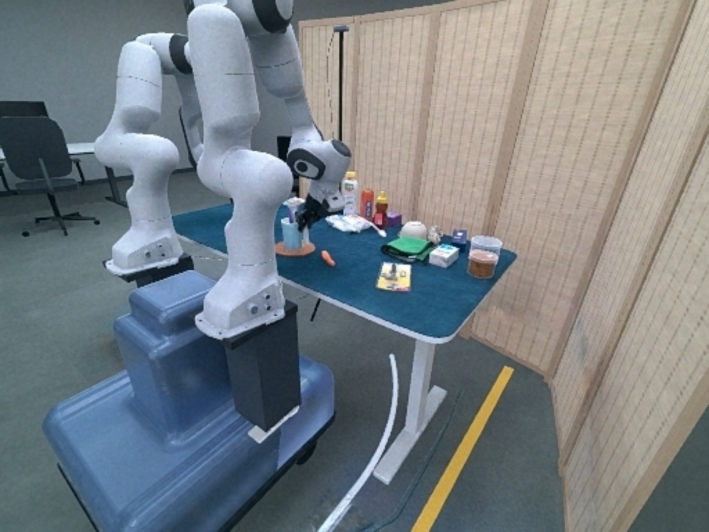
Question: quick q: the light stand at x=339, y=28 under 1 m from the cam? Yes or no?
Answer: No.

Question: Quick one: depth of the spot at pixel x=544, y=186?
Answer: Close to 1.56 m.

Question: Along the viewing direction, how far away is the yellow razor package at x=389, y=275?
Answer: About 1.06 m from the camera.

